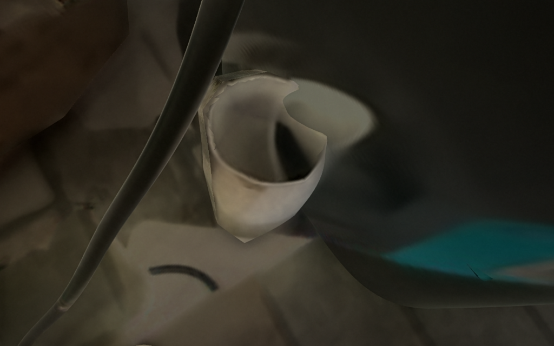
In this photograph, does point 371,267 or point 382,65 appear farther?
point 371,267

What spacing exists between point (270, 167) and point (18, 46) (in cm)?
20.5

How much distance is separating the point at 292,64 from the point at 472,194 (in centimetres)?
14.3

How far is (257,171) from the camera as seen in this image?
0.259m

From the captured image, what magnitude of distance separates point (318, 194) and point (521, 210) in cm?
18.4

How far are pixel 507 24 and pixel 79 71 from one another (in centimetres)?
34.3

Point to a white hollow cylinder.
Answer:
(268,188)

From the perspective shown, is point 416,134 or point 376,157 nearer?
point 416,134

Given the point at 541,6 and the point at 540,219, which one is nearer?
the point at 541,6

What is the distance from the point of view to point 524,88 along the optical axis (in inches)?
5.09

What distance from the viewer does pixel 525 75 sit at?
127mm

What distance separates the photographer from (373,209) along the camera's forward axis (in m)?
0.262

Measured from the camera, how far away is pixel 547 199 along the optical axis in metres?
0.147

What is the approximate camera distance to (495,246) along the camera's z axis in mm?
189

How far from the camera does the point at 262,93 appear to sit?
0.306 m

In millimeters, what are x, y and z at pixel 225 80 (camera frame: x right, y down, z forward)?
(-35, -63, 267)

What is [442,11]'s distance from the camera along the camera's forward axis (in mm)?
141

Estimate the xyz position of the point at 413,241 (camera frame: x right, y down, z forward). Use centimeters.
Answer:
(8.5, 4.3, 24.3)
